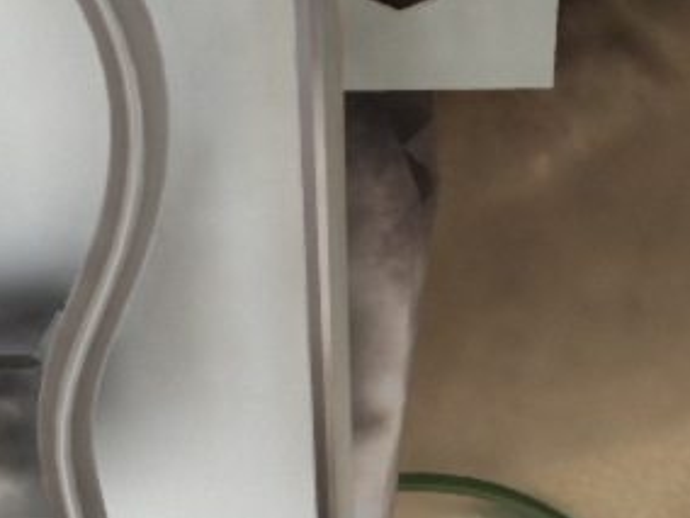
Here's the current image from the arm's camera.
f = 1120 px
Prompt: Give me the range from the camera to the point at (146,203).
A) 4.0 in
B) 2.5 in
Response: A)

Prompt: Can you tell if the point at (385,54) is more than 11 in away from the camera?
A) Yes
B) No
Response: B)

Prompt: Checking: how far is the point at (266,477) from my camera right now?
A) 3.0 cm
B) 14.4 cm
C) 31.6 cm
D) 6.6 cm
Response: B)

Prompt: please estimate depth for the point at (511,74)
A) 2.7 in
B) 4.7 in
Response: B)

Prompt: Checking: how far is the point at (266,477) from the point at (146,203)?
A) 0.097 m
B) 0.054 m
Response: B)

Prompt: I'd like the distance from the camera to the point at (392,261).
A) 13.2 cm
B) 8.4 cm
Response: A)

